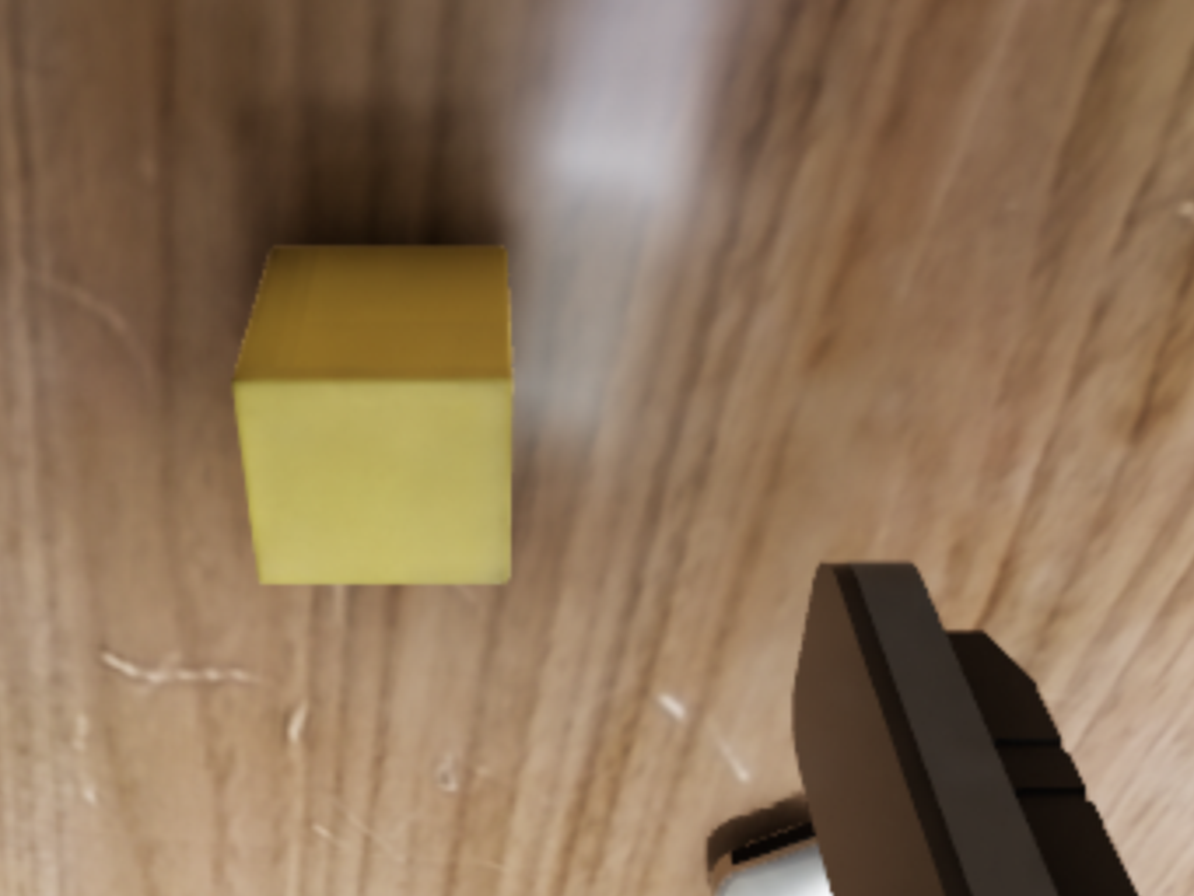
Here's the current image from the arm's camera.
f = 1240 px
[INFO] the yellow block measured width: 2.6 centimetres
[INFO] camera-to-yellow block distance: 11.5 centimetres
